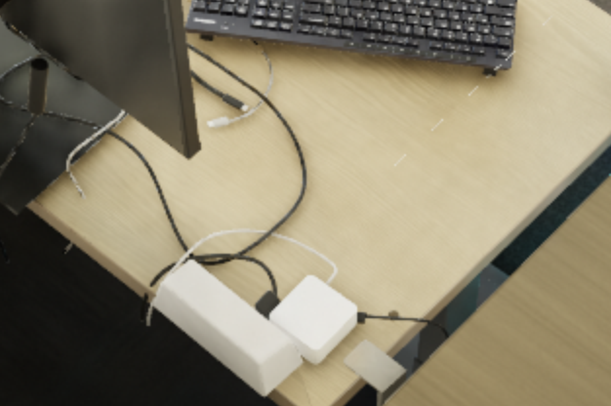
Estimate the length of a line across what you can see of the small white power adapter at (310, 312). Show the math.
Real size ≈ 8.6 cm
Edge pixels: (290, 292), (339, 342)
Size in pixels = √((339 - 290)² + (342 - 292)²) = 70 px
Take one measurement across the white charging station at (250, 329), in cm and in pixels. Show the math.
Real size ≈ 18.8 cm
Edge pixels: (178, 269), (296, 367)
Size in pixels = √((296 - 178)² + (367 - 269)²) = 153 px
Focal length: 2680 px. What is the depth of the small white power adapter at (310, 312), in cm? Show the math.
Depth = focal length · real size / size in pixels = 2680 · 8.6 / 70 = 329.3 cm
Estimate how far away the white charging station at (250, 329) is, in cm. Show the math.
Depth = focal length · real size / size in pixels = 2680 · 18.8 / 153 = 329.3 cm
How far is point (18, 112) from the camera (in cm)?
350.9
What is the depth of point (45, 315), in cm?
420.3
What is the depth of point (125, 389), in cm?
412.1
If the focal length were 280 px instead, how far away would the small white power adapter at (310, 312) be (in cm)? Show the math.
Depth = focal length · real size / size in pixels = 280 · 8.6 / 70 = 34.4 cm
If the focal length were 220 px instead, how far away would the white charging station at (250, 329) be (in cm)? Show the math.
Depth = focal length · real size / size in pixels = 220 · 18.8 / 153 = 27.0 cm
